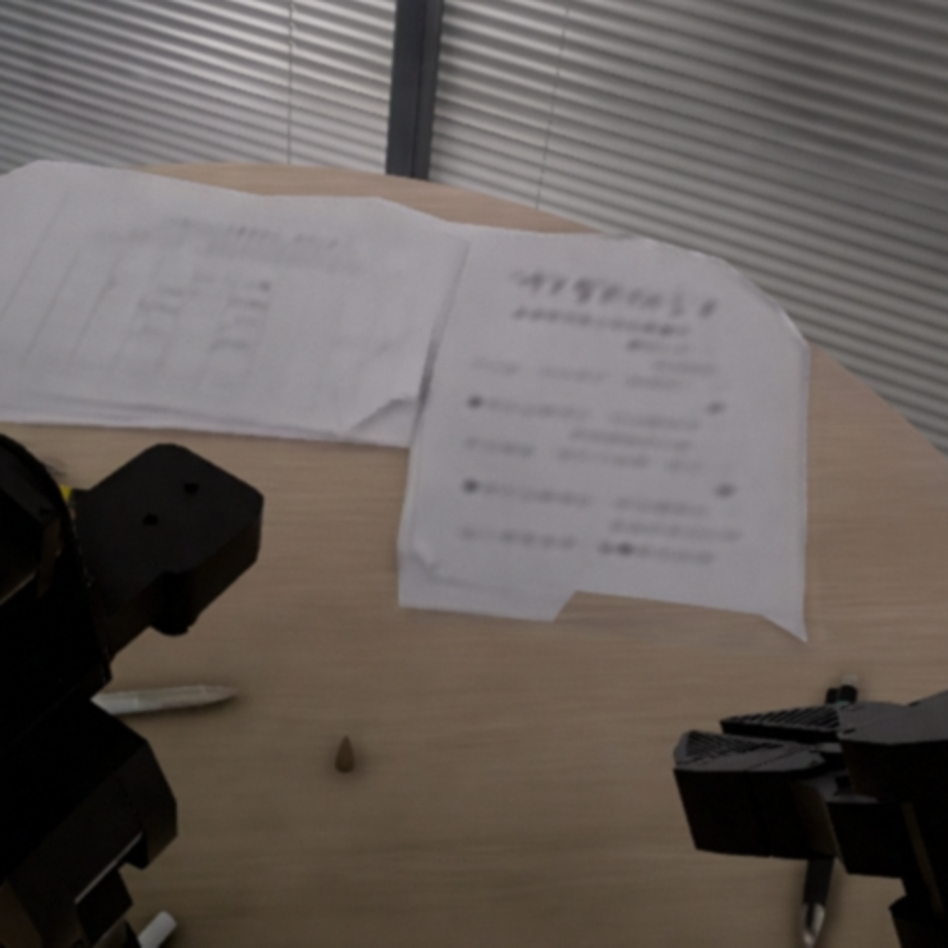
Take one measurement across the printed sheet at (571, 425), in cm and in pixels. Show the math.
Actual size ≈ 22.1 cm
Endpoints: (421, 415), (806, 443)
Apparent size = √((806 - 421)² + (443 - 415)²) = 386 px
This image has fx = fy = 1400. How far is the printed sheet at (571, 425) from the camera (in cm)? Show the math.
Distance = focal length · actual size / apparent size = 1400 · 22.1 / 386 = 80.2 cm
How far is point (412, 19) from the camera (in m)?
1.562
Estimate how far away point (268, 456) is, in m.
0.767
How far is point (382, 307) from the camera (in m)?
0.863
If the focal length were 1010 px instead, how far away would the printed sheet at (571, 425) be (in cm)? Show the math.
Distance = focal length · actual size / apparent size = 1010 · 22.1 / 386 = 57.8 cm
